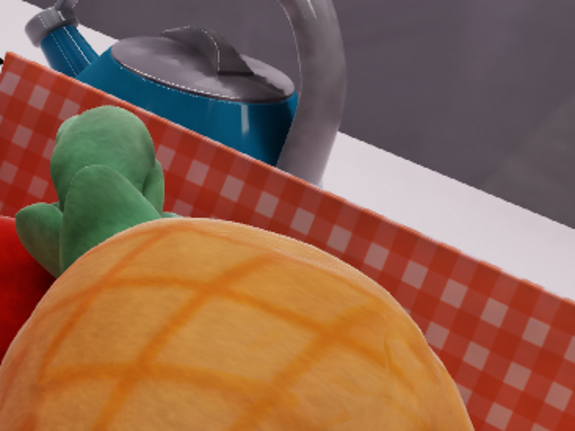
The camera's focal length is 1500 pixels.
Looking through the camera, the surface at (x=513, y=127) is about 1.239 meters away.
Looking through the camera, the blue kettle seen at (x=300, y=138) is about 0.539 meters away.
By my estimate, the surface at (x=306, y=284) is 0.231 meters from the camera.
Of the surface at (x=215, y=378) and the surface at (x=458, y=140), the one sitting further away is the surface at (x=458, y=140).
